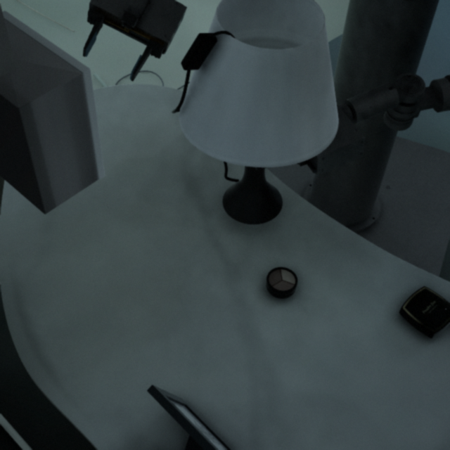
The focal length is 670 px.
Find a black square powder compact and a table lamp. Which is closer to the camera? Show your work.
Black square powder compact: at (423, 309), depth: about 102.7 cm
Table lamp: at (242, 95), depth: about 85.9 cm
Depths: 85.9 < 102.7
Closer: table lamp
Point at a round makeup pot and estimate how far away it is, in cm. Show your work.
Position in the image: (285, 278)
Opposite edges: (265, 283), (297, 283)
Apparent span = 297 - 265 = 32 px
Physical span: about 5.0 cm
Depth = focal length * physical span / apparent span = 670 * 5.0 / 32 = 104.7 cm
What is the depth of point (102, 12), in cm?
116.8
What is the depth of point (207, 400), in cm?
94.1
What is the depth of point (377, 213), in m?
1.618
